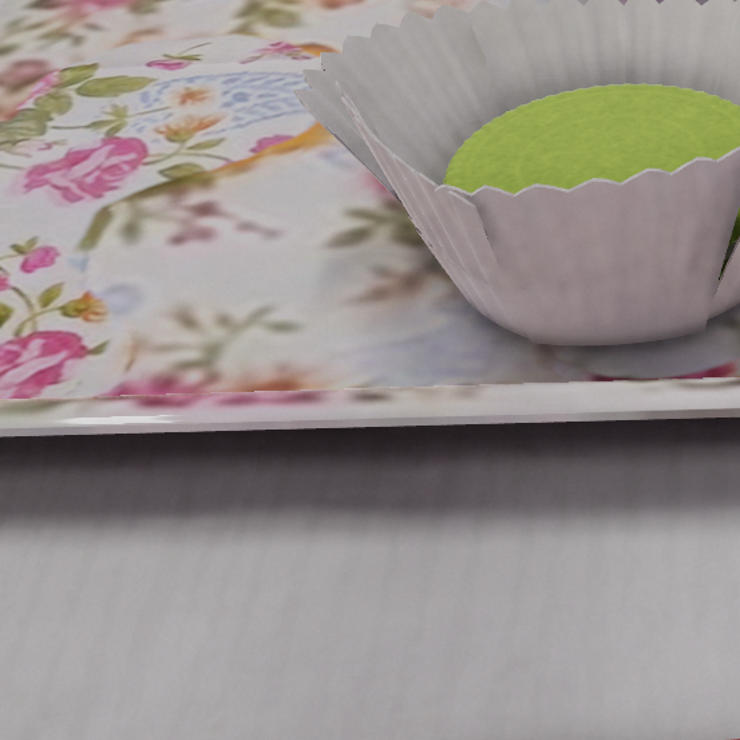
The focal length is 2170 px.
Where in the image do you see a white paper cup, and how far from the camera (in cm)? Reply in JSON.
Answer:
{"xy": [382, 87], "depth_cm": 29.8}

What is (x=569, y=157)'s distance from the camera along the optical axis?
287 mm

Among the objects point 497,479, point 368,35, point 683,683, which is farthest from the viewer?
point 368,35

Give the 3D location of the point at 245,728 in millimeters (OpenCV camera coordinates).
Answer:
(-13, 39, 235)

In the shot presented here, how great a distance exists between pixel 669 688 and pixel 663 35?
0.111m

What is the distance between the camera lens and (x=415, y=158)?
11.74 inches

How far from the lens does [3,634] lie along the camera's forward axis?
0.834 ft

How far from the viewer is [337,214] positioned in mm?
312

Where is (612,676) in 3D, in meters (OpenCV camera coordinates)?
(0.026, 0.033, 0.233)

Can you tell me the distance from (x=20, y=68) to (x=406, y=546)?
145mm

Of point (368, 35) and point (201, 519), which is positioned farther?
point (368, 35)

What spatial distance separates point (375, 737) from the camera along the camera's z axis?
231 millimetres

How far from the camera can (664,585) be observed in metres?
0.244

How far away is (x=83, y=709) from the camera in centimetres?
24.2

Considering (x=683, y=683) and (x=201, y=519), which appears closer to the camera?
(x=683, y=683)

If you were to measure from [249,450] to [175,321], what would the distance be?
0.089 ft

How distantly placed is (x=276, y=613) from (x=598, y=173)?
7.4 cm

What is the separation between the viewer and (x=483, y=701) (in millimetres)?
233
